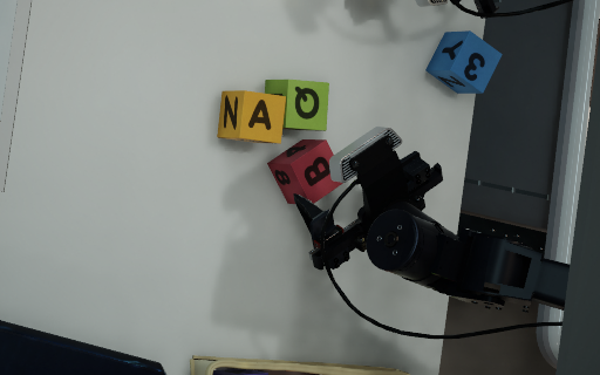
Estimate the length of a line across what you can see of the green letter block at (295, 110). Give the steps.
Real span ≈ 5.2 cm
Edges: (295, 130), (297, 79)
Apparent span = √((297 − 295)² + (130 − 79)²) = 51 px
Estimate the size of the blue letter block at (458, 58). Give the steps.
Real span ≈ 6.8 cm
Edges: (437, 47), (490, 76)
Apparent span = √((490 − 437)² + (76 − 47)²) = 60 px
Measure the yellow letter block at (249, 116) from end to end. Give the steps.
Real span ≈ 6.9 cm
Edges: (219, 113), (283, 120)
Apparent span = √((283 − 219)² + (120 − 113)²) = 64 px
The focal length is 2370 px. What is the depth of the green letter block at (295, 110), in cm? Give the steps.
Depth = focal length × real span ÷ apparent span = 2370 × 5.2 ÷ 51 = 241.6 cm
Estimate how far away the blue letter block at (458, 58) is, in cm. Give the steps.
Depth = focal length × real span ÷ apparent span = 2370 × 6.8 ÷ 60 = 268.6 cm
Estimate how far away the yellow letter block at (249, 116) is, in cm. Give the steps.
Depth = focal length × real span ÷ apparent span = 2370 × 6.9 ÷ 64 = 255.5 cm
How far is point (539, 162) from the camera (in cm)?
298.9
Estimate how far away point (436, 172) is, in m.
2.44
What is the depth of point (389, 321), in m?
2.57
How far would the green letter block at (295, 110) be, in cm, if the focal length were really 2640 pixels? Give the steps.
Depth = focal length × real span ÷ apparent span = 2640 × 5.2 ÷ 51 = 269.2 cm
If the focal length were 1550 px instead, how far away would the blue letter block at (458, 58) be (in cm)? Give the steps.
Depth = focal length × real span ÷ apparent span = 1550 × 6.8 ÷ 60 = 175.7 cm
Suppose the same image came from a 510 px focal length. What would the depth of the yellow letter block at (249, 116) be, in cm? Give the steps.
Depth = focal length × real span ÷ apparent span = 510 × 6.9 ÷ 64 = 55.0 cm
